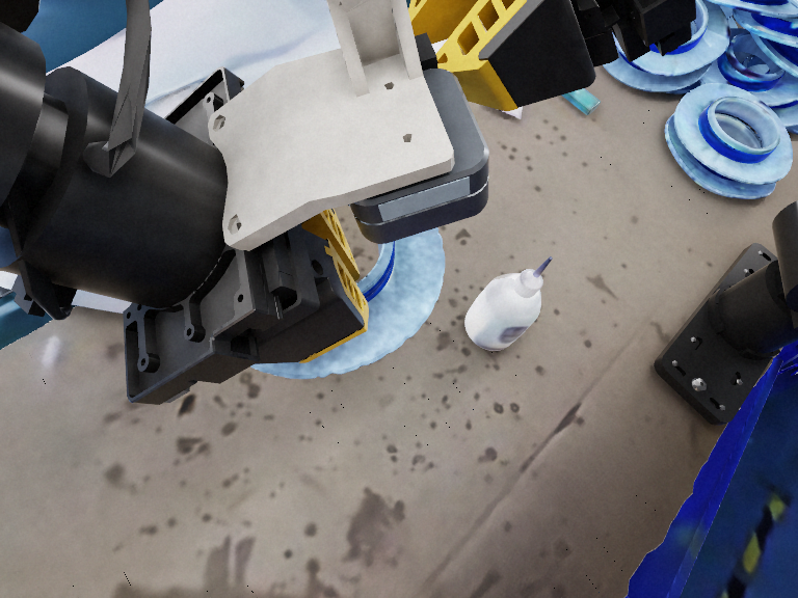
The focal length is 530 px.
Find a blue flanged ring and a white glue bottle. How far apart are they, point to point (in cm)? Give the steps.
Blue flanged ring: at (693, 121), depth ≈ 56.3 cm
White glue bottle: at (501, 311), depth ≈ 37.0 cm
Offset across the image ≈ 31.3 cm
Depth offset = 56.3 - 37.0 = 19.3 cm
Total distance = sqrt(offset across the image^2 + depth offset^2) = sqrt(31.3^2 + 19.3^2) = 36.8 cm
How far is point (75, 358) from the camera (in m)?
0.348
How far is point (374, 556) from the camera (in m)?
0.333
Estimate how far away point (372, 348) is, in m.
0.257
